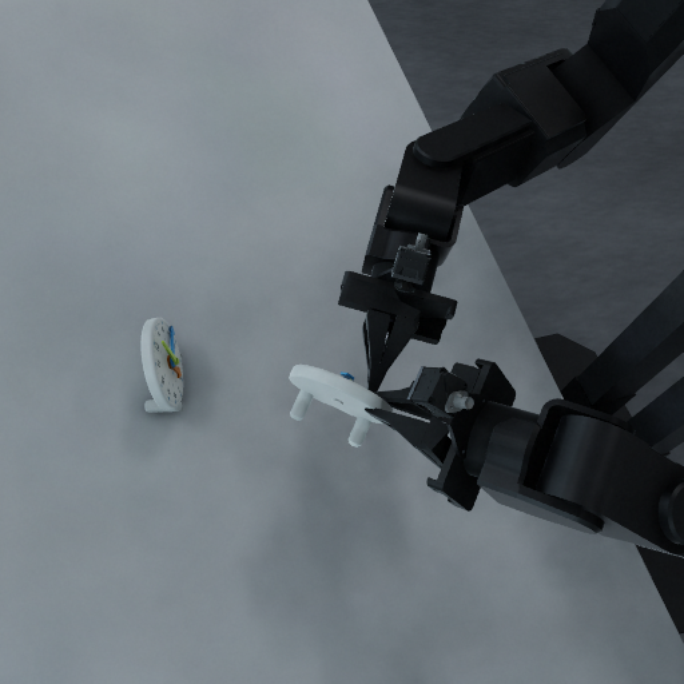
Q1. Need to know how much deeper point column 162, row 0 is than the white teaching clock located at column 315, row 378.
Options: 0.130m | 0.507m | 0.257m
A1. 0.507m

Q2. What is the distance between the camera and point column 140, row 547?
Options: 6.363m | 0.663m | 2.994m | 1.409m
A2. 0.663m

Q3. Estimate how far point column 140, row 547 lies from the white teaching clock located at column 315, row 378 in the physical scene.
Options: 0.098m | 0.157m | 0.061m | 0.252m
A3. 0.252m

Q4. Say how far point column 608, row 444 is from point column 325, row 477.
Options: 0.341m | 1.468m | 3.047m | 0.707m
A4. 0.341m

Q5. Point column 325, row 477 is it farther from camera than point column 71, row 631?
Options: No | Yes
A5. Yes

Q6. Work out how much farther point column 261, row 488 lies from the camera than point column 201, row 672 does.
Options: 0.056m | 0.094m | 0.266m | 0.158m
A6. 0.094m

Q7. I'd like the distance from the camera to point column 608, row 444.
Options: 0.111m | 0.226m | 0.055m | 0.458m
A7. 0.458m

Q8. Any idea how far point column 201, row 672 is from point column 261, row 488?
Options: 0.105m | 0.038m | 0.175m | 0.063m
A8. 0.175m

